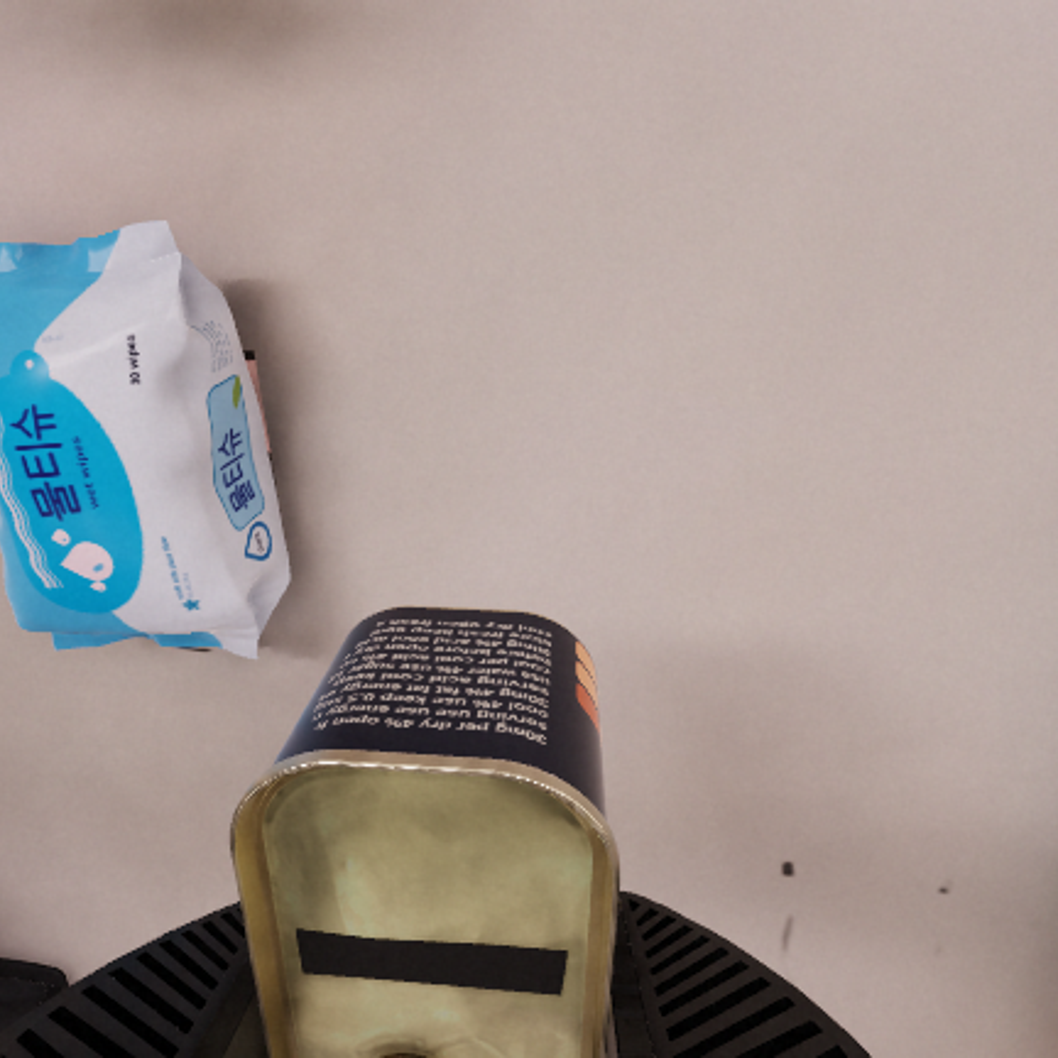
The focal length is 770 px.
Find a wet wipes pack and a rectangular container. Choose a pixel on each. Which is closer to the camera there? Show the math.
Wet wipes pack: at (116, 422), depth ≈ 21.6 cm
Rectangular container: at (397, 789), depth ≈ 10.8 cm
Depths: 10.8 < 21.6
Closer: rectangular container
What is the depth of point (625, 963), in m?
0.132
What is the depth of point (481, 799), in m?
0.107
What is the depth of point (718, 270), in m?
0.227
